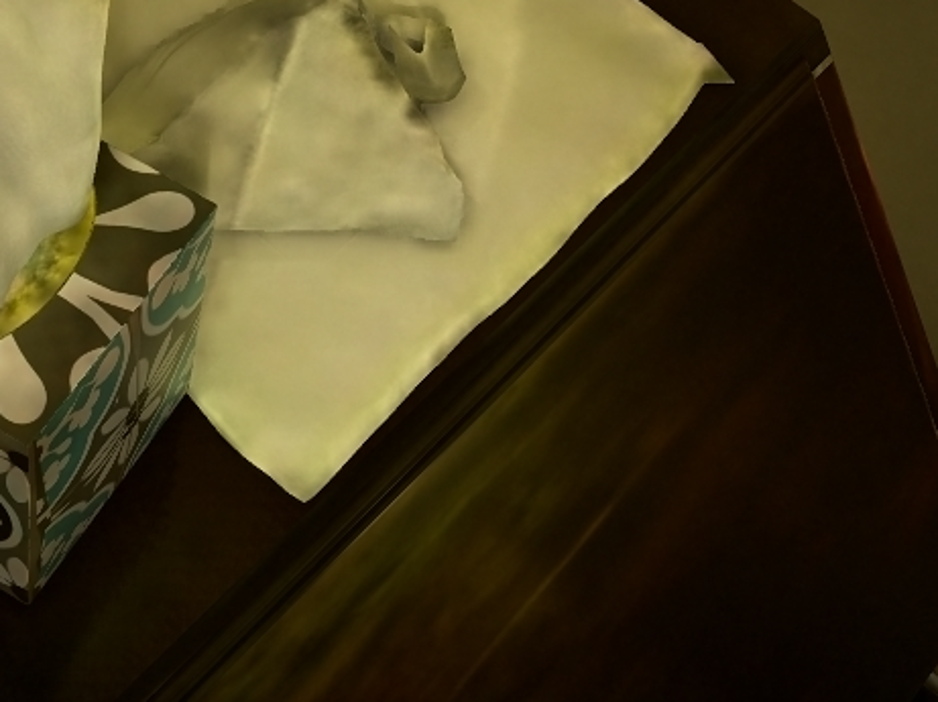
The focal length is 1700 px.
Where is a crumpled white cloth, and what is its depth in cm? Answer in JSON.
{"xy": [206, 106], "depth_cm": 71.0}
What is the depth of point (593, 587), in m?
0.74
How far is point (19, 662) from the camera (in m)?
0.61
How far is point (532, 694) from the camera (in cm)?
71.9
